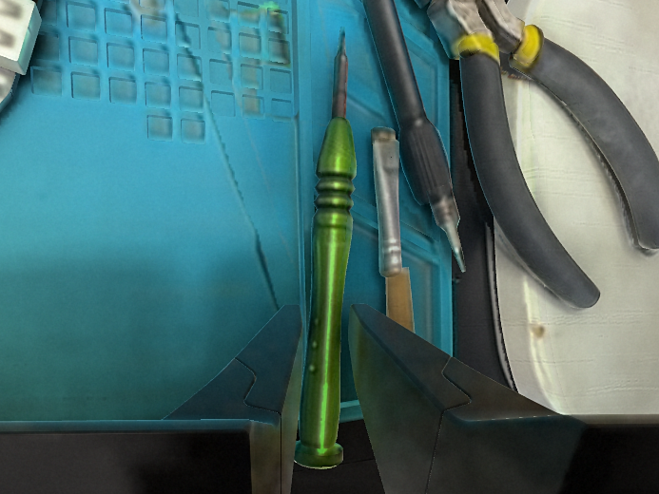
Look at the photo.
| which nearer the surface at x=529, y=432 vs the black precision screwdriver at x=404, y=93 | The surface at x=529, y=432 |
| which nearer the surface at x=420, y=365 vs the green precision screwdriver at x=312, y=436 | The surface at x=420, y=365 |
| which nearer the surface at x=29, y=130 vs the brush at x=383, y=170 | The surface at x=29, y=130 |
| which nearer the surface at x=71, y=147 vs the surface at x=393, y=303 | The surface at x=71, y=147 |
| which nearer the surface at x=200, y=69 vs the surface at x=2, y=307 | The surface at x=2, y=307 |
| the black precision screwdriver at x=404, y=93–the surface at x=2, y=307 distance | 0.114 meters |
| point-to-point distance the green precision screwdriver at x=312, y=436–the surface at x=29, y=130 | 0.098 meters |
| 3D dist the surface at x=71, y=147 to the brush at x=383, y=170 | 0.079 meters |
